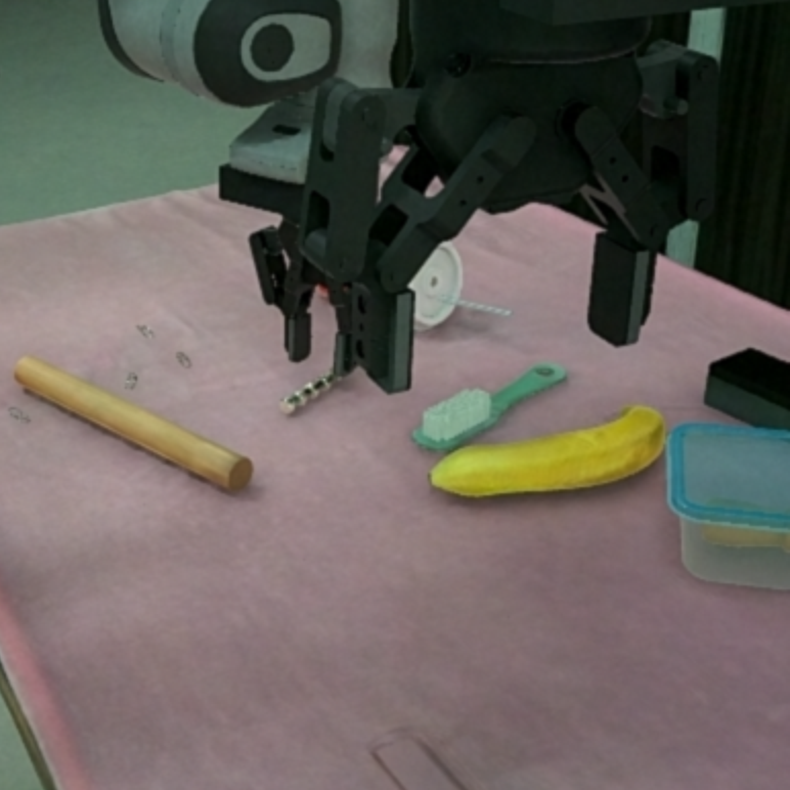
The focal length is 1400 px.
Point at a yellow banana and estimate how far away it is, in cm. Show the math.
Location: (600, 465)
Endpoints: (442, 488), (665, 431)
Apparent size = sqrt((665 - 442)^2 + (488 - 431)^2) = 230 px
Actual size: about 16.7 cm
Depth = focal length * actual size / apparent size = 1400 * 16.7 / 230 = 101.7 cm
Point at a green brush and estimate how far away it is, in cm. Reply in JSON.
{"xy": [445, 420], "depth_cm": 102.7}
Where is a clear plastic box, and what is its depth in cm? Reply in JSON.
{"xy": [752, 555], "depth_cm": 85.1}
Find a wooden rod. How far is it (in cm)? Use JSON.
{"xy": [201, 459], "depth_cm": 98.9}
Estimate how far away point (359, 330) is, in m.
0.464
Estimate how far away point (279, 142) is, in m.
0.986
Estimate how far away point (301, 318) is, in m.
1.114
